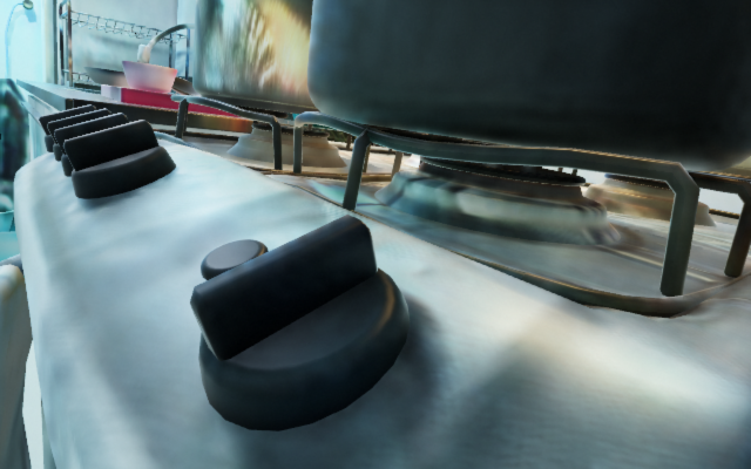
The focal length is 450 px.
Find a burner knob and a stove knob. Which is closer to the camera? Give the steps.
Burner knob: at (127, 155), depth ≈ 22.5 cm
Stove knob: at (336, 337), depth ≈ 8.7 cm
Depths: 8.7 < 22.5
Closer: stove knob
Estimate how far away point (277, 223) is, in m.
0.154
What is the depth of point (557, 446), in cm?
6.9
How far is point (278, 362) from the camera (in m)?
0.083
